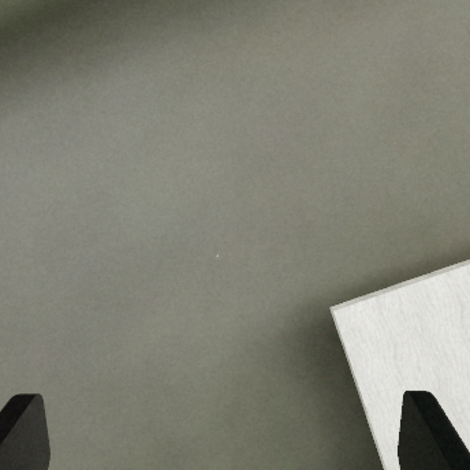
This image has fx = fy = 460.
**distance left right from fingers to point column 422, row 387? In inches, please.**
7.6 inches to the right or so.

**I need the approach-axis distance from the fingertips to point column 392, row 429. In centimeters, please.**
Still 30.7 centimeters.

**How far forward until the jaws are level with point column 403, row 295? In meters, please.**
Around 0.341 meters forward.

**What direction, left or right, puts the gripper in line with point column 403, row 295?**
From what I can see, right.

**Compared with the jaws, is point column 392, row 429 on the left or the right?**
Going by the photo, right.

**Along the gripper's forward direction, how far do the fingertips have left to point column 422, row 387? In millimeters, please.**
Point column 422, row 387: 318 millimeters.

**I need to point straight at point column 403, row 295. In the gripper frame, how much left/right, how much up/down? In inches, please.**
It's 6.7 inches to the right and 4.9 inches down in the gripper's frame.

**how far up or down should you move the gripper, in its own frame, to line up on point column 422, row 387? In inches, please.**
Go 8.6 inches down.

